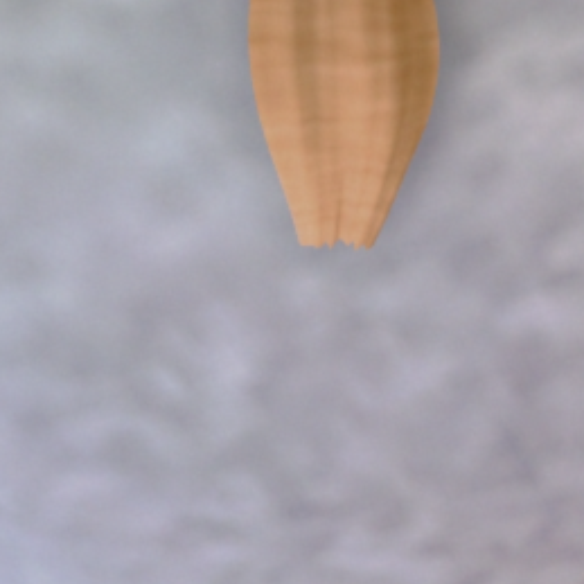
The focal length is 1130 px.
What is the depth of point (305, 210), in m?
0.193
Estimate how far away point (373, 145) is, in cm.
18.0
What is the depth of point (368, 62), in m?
0.169
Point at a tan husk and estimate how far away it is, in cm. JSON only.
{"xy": [370, 118], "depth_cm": 17.5}
